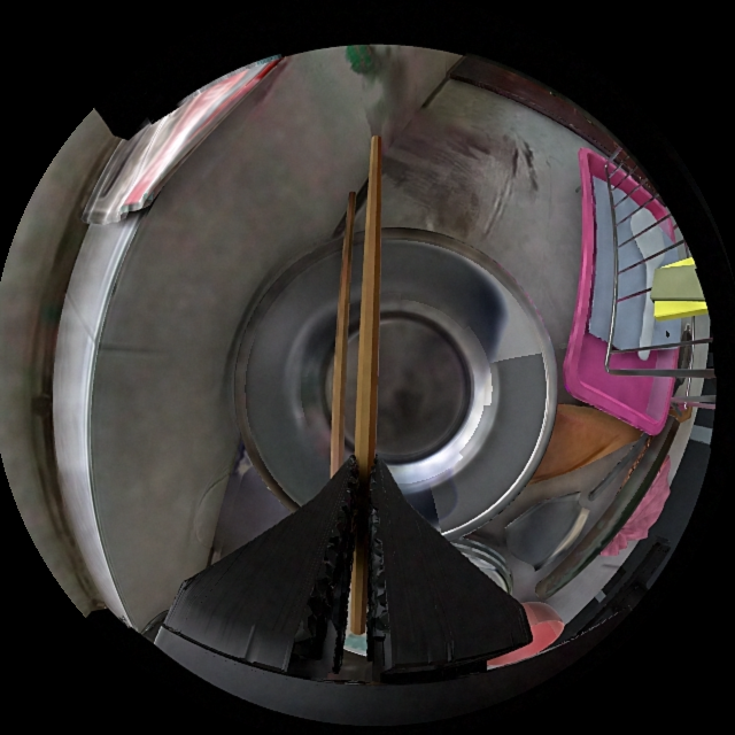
Operator: The steel wok spatula @ [549, 539] is how far from the camera? (Unit: millimeters)
Robot: ~176 mm
Operator: Of the wooden chopsticks @ [372, 242] and the chopstick @ [340, 341], which is a longer way from the camera?
Robot: the chopstick
Operator: Find which of the pink tray @ [582, 353] and the spot at [247, 224] lies farther from the camera.
Robot: the pink tray @ [582, 353]
Operator: Work out how far the dark rolling pin @ [612, 517] is from the camera's viewpoint. (Unit: millimeters)
Robot: ~144 mm
Operator: Nearer to camera: the spot at [543, 446], or the spot at [263, 524]?
Robot: the spot at [543, 446]
Operator: I'd like the distance from the camera to the spot at [589, 332]. (Unit: millimeters)
Robot: ~155 mm
Operator: Tell me how far into the scene the spot at [519, 214] sits, measured from the camera. (Unit: millimeters)
Robot: ~186 mm
